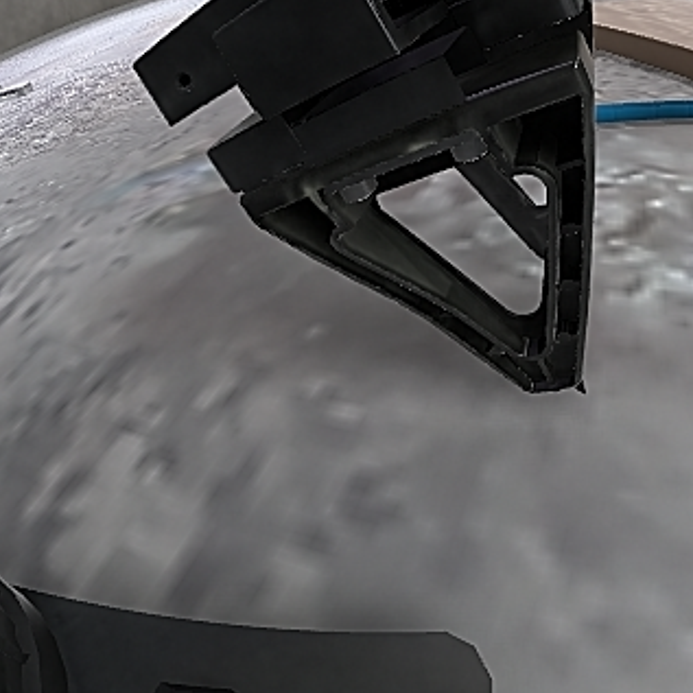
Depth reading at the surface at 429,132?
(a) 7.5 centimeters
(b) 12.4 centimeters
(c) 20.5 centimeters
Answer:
a
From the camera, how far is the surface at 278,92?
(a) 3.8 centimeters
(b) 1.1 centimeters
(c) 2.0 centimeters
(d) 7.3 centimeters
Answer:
d
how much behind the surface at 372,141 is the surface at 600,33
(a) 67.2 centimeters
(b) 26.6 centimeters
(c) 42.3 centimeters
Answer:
b
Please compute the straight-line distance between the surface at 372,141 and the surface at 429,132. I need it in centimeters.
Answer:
1.0 centimeters
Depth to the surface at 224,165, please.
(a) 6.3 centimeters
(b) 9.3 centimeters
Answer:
b
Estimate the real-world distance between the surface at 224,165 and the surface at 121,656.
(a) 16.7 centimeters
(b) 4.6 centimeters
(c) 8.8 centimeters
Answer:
c
